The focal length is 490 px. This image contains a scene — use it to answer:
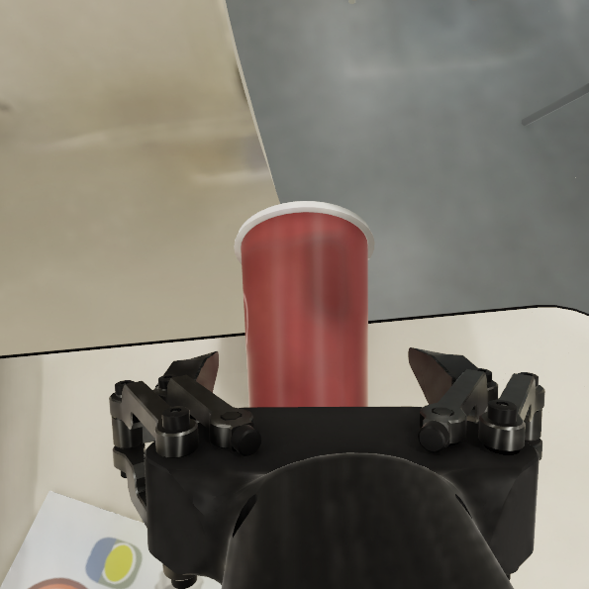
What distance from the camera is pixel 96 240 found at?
2.258ft

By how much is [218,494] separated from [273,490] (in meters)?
0.02

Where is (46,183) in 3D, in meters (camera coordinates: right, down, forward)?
(-0.304, -0.136, 0.589)

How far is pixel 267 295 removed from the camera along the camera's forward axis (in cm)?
27.2

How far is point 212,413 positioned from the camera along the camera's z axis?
125 mm

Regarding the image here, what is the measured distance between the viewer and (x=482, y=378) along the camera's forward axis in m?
0.15

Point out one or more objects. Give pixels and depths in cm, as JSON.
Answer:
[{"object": "red paper cup", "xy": [289, 297], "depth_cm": 26.5}]

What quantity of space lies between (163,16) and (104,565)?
419mm

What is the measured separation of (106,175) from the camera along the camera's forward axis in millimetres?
616

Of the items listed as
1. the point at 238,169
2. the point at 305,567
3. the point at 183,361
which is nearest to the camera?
the point at 305,567

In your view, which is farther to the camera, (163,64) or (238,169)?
(238,169)

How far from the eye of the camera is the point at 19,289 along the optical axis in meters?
0.67

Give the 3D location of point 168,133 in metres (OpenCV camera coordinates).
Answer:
(-0.147, -0.189, 0.564)

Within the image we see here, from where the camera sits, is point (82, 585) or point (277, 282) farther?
point (82, 585)

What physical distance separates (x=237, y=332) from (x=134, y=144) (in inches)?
10.54

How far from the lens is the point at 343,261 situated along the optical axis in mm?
279

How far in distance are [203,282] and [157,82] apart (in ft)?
0.92

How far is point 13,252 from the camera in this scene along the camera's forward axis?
666mm
